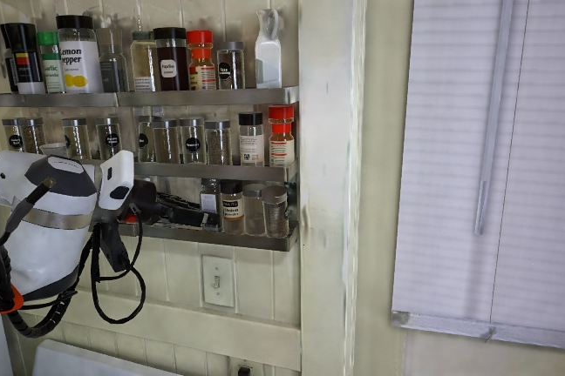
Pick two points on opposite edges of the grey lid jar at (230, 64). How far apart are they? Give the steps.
True size ≈ 4.2 cm
Edges: (218, 65), (244, 64)
Size in the image = sqrt((244 - 218)^2 + (65 - 64)^2) = 26 px
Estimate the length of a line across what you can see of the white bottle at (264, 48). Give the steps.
True size ≈ 4.1 cm
Edges: (254, 49), (280, 48)
Size in the image = sqrt((280 - 254)^2 + (49 - 48)^2) = 26 px
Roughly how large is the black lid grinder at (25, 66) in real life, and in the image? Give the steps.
True size ≈ 12.9 cm
Edges: (19, 22), (30, 93)
Size in the image = sqrt((30 - 19)^2 + (93 - 22)^2) = 72 px
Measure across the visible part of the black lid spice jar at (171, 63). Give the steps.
True size ≈ 10.0 cm
Edges: (169, 27), (173, 90)
Size in the image = sqrt((173 - 169)^2 + (90 - 27)^2) = 63 px
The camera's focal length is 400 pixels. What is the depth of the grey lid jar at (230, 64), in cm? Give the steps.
Depth = focal length * true size / size in the image = 400 * 4.2 / 26 = 64.6 cm
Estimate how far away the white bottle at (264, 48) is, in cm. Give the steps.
Depth = focal length * true size / size in the image = 400 * 4.1 / 26 = 63.1 cm
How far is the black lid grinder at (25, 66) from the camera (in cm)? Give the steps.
Depth = focal length * true size / size in the image = 400 * 12.9 / 72 = 71.7 cm
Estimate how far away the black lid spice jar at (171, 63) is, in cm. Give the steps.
Depth = focal length * true size / size in the image = 400 * 10.0 / 63 = 63.5 cm
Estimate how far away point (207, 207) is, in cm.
73.9
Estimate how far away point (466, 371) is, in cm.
86.5
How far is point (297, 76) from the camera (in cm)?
68.2
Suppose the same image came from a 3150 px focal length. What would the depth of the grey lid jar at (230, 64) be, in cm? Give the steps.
Depth = focal length * true size / size in the image = 3150 * 4.2 / 26 = 508.8 cm
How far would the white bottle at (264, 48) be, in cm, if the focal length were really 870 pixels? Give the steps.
Depth = focal length * true size / size in the image = 870 * 4.1 / 26 = 137.2 cm
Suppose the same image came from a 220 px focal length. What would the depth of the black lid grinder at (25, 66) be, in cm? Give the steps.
Depth = focal length * true size / size in the image = 220 * 12.9 / 72 = 39.4 cm
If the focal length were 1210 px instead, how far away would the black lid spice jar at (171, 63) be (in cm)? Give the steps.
Depth = focal length * true size / size in the image = 1210 * 10.0 / 63 = 192.1 cm
